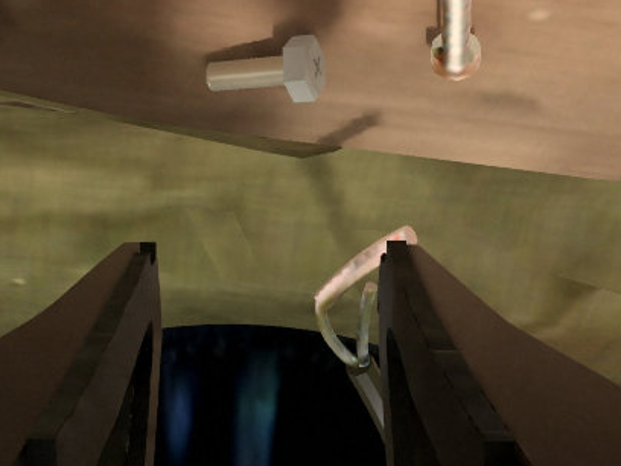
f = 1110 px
1. distance camera the spot at 134,414
[centimetres] A rough figure will do.
Roughly 14 cm.
2. Work out whether the short bolt near 286,69 or the spot at 37,247 is the more distant one.
The spot at 37,247 lies farther out.
3. How far apart are the long screw near 449,58 and the spot at 291,229 in real space, point to point in centimetres? A rough figure will do.
About 8 cm apart.
4. Distance of the spot at 309,215 from the lens in centimetres? A rough figure will do.
Maybe 25 cm.
5. What is the distance between the camera and the spot at 446,326 in centimetres? A rough figure will do.
About 12 cm.
6. If I drew a straight line from the spot at 309,215 to the short bolt near 286,69, how long would it be in centimetres? A rough figure will do.
Around 7 cm.
7. Calculate the distance from the spot at 134,414 to the spot at 37,247. [centimetres] A rough figure will do.
I'd say 10 cm.
8. What's the depth of the long screw near 449,58 in this frame in centimetres? A rough figure will do.
I'd estimate 18 cm.
